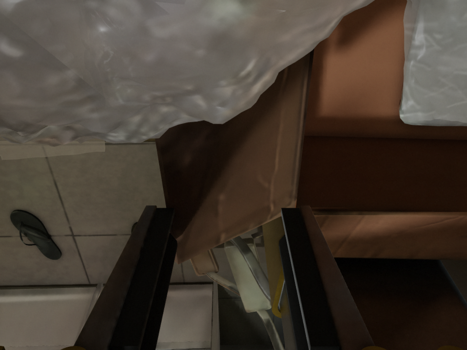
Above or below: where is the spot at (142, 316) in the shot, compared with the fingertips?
Below

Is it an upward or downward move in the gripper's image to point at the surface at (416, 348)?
Down

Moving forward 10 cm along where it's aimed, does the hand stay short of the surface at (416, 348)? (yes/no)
No

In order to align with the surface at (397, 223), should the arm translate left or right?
Right

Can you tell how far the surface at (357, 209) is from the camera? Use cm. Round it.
About 24 cm

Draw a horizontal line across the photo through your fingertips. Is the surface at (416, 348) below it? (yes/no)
Yes

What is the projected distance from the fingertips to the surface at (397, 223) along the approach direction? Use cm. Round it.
About 8 cm

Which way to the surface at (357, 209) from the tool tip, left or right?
Right

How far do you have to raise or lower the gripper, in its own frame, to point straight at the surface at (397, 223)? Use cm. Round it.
5 cm down

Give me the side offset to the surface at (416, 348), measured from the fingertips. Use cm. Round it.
14 cm to the right

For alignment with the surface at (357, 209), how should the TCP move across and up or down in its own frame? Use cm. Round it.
8 cm to the right / 4 cm down

